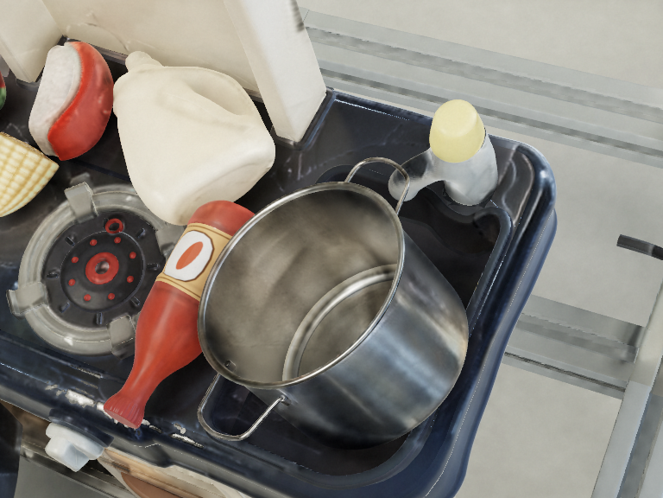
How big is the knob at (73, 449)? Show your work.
Physical span ≈ 2.4 cm
Edge pixels: (45, 434), (91, 459)
Span in the image = √((91 - 45)² + (459 - 434)²) = 52 px
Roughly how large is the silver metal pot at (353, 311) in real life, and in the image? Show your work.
Physical span ≈ 11.0 cm
Edge pixels: (265, 206), (367, 448)
Span in the image = √((367 - 265)² + (448 - 206)²) = 263 px
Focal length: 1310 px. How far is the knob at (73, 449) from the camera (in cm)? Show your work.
Depth = focal length × physical span / span in the image = 1310 × 2.4 / 52 = 60.5 cm
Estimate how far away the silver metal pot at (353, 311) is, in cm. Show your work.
Depth = focal length × physical span / span in the image = 1310 × 11.0 / 263 = 54.8 cm
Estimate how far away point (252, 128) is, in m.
0.590
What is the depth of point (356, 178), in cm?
60.1
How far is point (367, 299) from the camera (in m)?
0.588
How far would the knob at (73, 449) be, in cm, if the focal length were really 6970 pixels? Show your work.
Depth = focal length × physical span / span in the image = 6970 × 2.4 / 52 = 321.7 cm
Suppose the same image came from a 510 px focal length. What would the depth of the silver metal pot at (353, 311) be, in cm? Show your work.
Depth = focal length × physical span / span in the image = 510 × 11.0 / 263 = 21.3 cm
